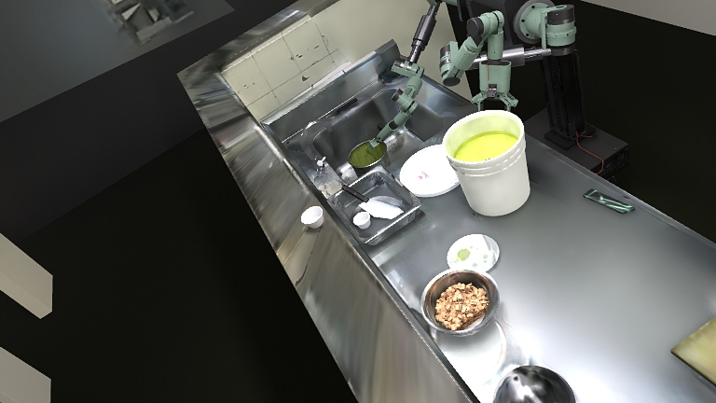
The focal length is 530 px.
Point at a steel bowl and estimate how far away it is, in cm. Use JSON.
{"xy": [454, 276], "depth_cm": 161.9}
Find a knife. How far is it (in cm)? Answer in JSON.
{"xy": [374, 208], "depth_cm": 201.1}
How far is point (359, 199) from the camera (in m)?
2.04
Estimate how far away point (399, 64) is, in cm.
245.0
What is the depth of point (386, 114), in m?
2.69
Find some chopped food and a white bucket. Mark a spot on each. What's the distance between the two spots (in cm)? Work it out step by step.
Chopped food: pixel (452, 291), depth ≈ 159.8 cm
White bucket: pixel (478, 184), depth ≈ 169.6 cm
Difference in the image plane ≈ 34.0 cm
Depth difference = 169.6 − 159.8 = 9.8 cm
Straight-line distance = √(difference in the image plane² + depth difference²) = √(34.0² + 9.8²) = 35.4 cm
